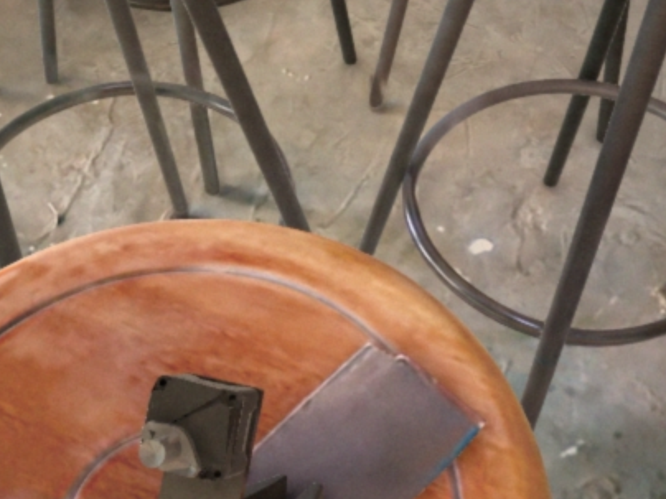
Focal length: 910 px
1. what is distance of point (500, 71) to the camera
Use a full sentence.
From the look of it, point (500, 71) is 63.0 inches from the camera.
2. I'd like the distance from the camera to point (353, 303). Tell me briefly.
The camera is separated from point (353, 303) by 17.4 inches.
3. Range to point (353, 188)? Tell me briefly.
Along the camera's viewing axis, point (353, 188) is 57.3 inches out.
4. I'd like the distance from the camera to point (445, 461). Tell me briefly.
The camera depth at point (445, 461) is 15.3 inches.
5. Which is more close to camera, point (246, 101) or point (503, 356)? Use a full sentence.
Of point (246, 101) and point (503, 356), the camera is closer to point (246, 101).
6. depth of point (604, 183)
Use a full sentence.
Seen from the camera, point (604, 183) lies at a depth of 30.3 inches.
